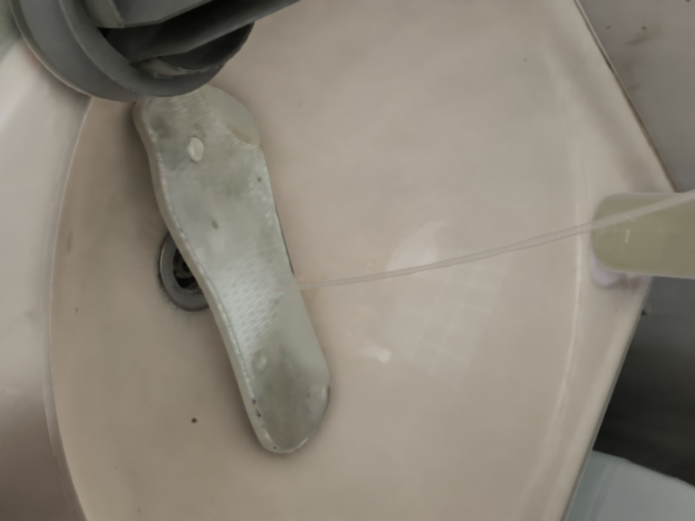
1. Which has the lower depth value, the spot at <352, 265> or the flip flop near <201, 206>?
the flip flop near <201, 206>
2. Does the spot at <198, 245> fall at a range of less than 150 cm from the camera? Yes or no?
yes
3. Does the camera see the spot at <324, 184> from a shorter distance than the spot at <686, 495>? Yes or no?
yes
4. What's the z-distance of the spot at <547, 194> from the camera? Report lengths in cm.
approximately 77.5 cm
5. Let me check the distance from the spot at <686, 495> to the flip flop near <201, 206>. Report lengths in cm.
approximately 50.9 cm
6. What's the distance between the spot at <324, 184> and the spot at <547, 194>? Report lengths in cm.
approximately 16.4 cm
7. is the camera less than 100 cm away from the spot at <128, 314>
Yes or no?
yes
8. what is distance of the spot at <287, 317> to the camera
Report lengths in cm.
approximately 71.9 cm
